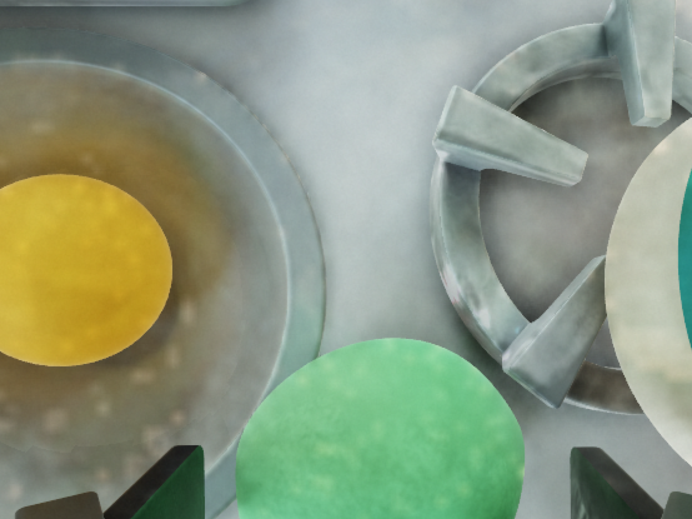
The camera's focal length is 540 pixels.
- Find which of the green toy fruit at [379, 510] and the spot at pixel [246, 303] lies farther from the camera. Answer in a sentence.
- I think the spot at pixel [246, 303].
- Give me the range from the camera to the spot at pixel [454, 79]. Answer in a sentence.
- That's 7.3 in.
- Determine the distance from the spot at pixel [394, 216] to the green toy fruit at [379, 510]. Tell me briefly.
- ~3.8 in
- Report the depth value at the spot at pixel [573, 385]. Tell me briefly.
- About 6.2 in from the camera.
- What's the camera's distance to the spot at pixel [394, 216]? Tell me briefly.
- About 6.9 in.
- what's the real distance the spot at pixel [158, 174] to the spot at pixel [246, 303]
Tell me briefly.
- Around 2.4 in, point to point.
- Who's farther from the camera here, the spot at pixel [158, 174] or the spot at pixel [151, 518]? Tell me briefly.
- The spot at pixel [158, 174], I'd say.
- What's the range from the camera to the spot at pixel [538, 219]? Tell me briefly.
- Roughly 7.0 in from the viewpoint.
